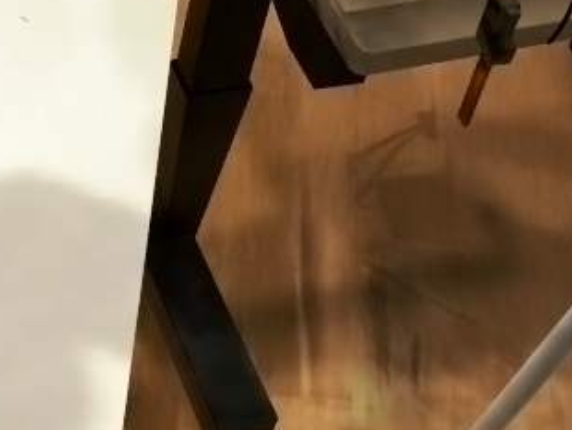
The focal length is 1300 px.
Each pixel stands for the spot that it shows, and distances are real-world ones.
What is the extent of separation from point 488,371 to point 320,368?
234 millimetres

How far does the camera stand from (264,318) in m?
1.75

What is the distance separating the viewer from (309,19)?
3.650 feet

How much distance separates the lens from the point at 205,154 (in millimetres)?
1504

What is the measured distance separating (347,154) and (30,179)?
1171 mm

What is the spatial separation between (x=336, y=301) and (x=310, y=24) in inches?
29.10

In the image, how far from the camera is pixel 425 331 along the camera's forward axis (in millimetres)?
1795

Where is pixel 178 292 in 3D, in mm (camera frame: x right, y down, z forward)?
(-130, 93, 1560)

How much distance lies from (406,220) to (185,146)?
53.3 centimetres

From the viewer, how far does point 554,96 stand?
7.082 feet

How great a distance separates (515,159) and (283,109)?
0.36m

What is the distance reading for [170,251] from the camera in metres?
1.60

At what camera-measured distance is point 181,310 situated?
154.3 cm

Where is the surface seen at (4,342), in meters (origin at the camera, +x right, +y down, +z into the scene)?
(-0.166, 0.075, 0.754)

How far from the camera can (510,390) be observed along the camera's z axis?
0.93 m

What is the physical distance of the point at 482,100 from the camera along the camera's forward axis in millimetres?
2117

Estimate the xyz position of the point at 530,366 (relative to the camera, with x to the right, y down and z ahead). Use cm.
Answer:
(16.7, 10.4, 90.4)
